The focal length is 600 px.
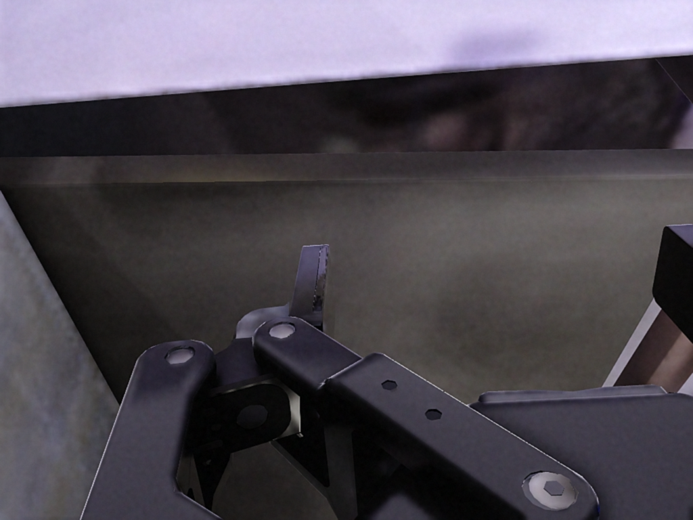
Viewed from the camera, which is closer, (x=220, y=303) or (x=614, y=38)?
(x=614, y=38)

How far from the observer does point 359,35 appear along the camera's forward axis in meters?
0.150

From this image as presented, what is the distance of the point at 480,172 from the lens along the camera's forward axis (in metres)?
0.319

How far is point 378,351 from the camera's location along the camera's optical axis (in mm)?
431

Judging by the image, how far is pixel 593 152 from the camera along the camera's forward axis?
13.00 inches

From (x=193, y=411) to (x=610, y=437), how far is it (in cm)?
6.4

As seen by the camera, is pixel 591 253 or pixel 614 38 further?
pixel 591 253

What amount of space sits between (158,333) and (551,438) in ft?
1.181

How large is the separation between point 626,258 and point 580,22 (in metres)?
0.248

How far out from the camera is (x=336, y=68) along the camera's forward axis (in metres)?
0.156

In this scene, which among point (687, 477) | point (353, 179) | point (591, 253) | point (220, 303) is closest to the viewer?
point (687, 477)

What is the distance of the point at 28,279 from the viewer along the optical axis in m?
0.336

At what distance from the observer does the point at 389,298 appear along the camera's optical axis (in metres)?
0.387

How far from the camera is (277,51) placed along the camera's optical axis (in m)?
0.153

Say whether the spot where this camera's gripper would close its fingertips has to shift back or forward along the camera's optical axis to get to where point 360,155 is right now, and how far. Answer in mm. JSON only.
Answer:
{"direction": "forward", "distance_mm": 160}

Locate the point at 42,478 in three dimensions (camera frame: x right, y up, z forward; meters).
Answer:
(-0.177, -0.127, 0.350)

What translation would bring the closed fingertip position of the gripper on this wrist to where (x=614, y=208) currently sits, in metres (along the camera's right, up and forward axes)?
(0.110, 0.025, 0.164)

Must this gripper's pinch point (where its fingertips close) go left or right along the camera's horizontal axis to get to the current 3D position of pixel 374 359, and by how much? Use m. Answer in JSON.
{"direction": "left", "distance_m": 0.034}

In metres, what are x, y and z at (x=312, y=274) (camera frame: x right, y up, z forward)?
(-0.008, -0.003, 0.139)

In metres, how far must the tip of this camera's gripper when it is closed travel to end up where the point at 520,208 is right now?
0.175

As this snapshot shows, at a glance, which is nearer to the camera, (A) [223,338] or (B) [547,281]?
(B) [547,281]

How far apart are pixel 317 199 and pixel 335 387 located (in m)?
0.238

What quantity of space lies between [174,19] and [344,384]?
4.07 inches

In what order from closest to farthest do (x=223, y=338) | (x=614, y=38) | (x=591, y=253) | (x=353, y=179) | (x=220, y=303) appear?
(x=614, y=38)
(x=353, y=179)
(x=591, y=253)
(x=220, y=303)
(x=223, y=338)

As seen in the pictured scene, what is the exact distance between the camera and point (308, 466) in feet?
0.369

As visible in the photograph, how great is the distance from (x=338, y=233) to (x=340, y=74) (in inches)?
7.42

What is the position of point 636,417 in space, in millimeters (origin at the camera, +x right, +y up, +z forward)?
(44, -24, 91)
